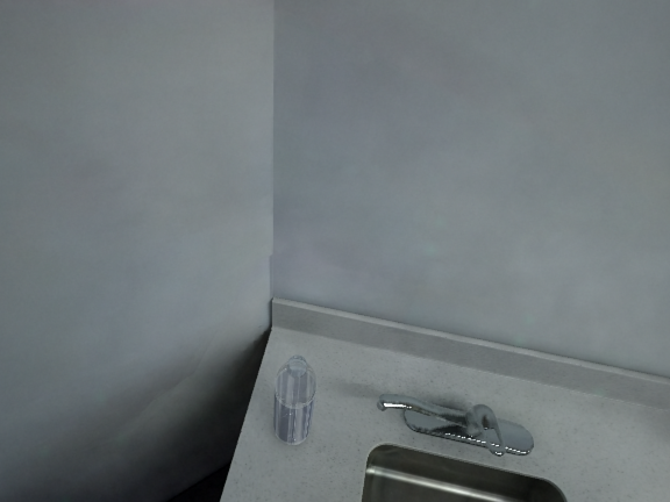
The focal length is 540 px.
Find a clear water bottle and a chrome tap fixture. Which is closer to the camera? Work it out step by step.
Clear water bottle: pixel (296, 395), depth ≈ 86.9 cm
Chrome tap fixture: pixel (486, 420), depth ≈ 99.5 cm
Depths: 86.9 < 99.5
Closer: clear water bottle
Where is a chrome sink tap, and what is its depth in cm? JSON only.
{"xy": [392, 400], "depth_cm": 96.3}
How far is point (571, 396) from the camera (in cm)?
114.2
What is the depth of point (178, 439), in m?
1.39
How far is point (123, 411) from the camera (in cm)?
113.3
